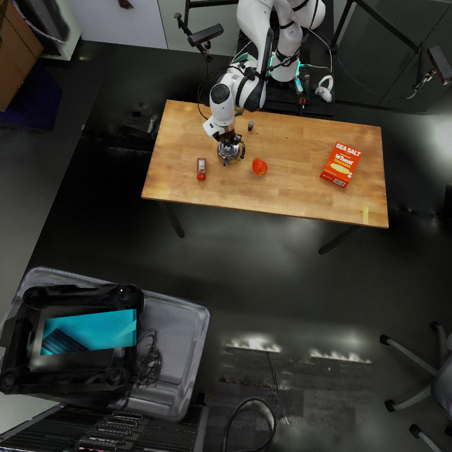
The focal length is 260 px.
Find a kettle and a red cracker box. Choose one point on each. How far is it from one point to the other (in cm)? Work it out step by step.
Kettle: at (225, 160), depth ~ 124.8 cm
Red cracker box: at (339, 169), depth ~ 125.4 cm
Difference across the image ~ 55.4 cm
Depth difference = 125.4 - 124.8 = 0.6 cm
Distance = sqrt(difference across the image**2 + depth difference**2) = sqrt(55.4**2 + 0.6**2) = 55.4 cm
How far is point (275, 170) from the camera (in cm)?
130.3
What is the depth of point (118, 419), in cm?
106.9
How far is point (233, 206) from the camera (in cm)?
122.8
